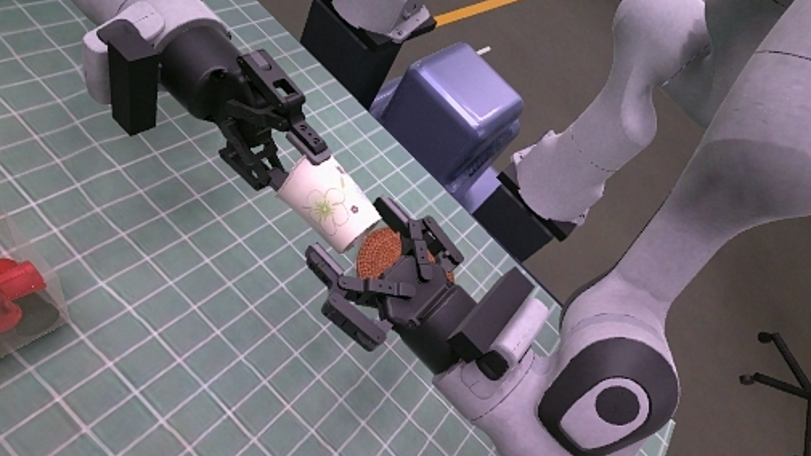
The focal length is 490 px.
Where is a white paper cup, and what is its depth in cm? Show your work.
Position in the image: (333, 214)
Edge pixels: (309, 224), (350, 178)
Size in pixels = √((350 - 309)² + (224 - 178)²) = 62 px
Real size ≈ 5.6 cm
Depth = focal length × real size / size in pixels = 490 × 5.6 / 62 = 44.3 cm
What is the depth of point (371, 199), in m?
0.748
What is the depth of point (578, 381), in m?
0.379
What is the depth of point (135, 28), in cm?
40.8
